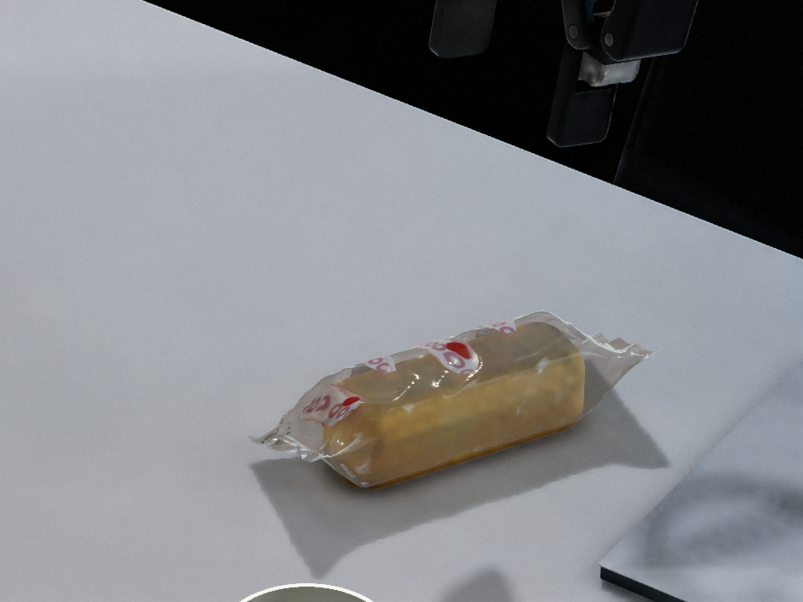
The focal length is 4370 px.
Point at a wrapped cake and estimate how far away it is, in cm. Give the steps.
Location: (551, 357)
Edges: (438, 338), (476, 458)
Span in the image = √((476 - 438)² + (458 - 338)²) = 126 px
Actual span ≈ 4.5 cm
Distance from the camera = focal length × actual span / span in the image = 4370 × 4.5 / 126 = 156.1 cm
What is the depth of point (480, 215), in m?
1.690
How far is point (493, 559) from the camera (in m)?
1.509
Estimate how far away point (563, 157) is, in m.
2.122
